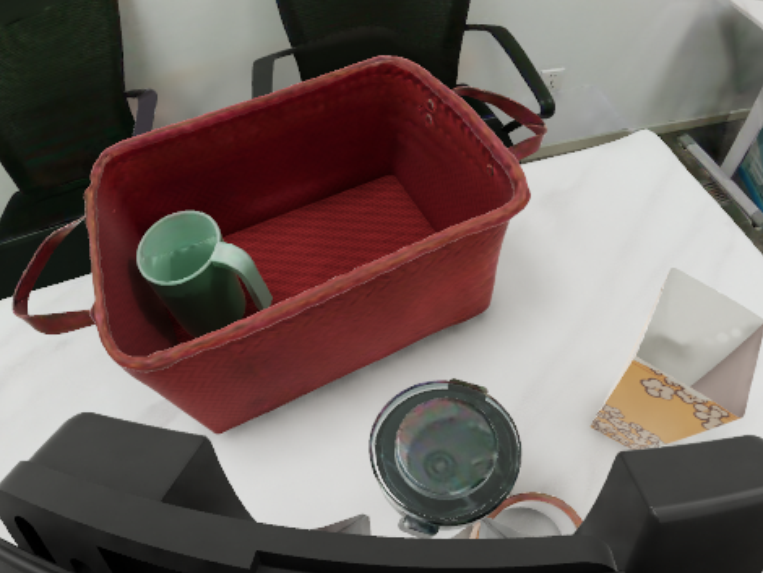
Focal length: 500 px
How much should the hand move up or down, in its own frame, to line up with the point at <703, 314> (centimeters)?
3.9 down
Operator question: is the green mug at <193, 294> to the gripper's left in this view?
Yep
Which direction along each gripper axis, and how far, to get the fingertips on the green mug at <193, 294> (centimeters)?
21.7 to the left, then 4.0 down, then 26.6 forward
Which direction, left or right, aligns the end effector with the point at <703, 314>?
right
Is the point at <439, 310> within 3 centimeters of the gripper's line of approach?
Nope
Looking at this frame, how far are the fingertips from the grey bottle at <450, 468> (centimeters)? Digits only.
8.9
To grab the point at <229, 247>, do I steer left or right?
left
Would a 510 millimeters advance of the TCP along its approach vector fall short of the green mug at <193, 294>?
Nope
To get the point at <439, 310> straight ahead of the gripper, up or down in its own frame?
down
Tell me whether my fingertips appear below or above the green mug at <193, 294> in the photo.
Below
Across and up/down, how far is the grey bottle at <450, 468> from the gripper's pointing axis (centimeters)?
0.9 to the right, then 4.5 down
